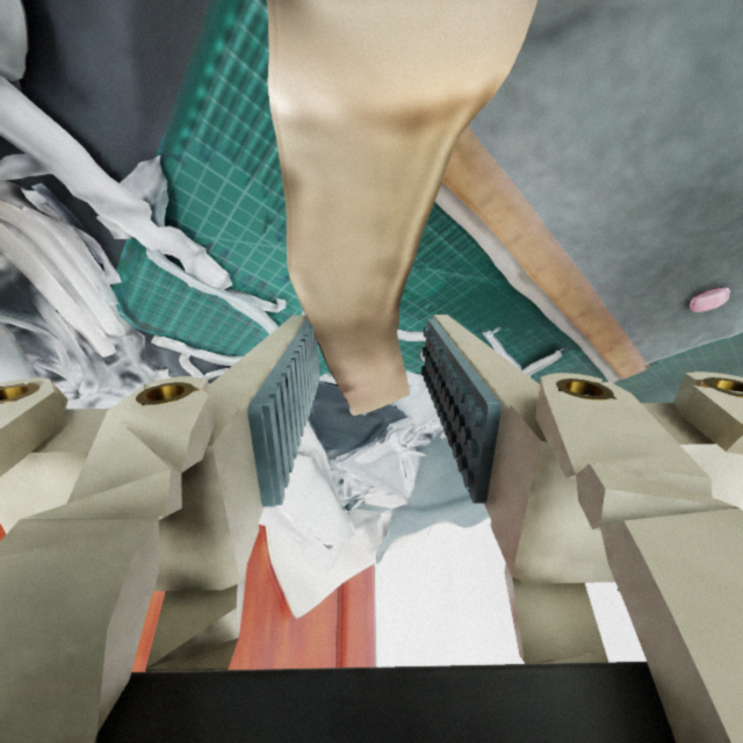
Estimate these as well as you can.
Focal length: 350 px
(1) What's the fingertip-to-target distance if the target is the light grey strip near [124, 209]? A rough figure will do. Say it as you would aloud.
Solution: Seventeen centimetres
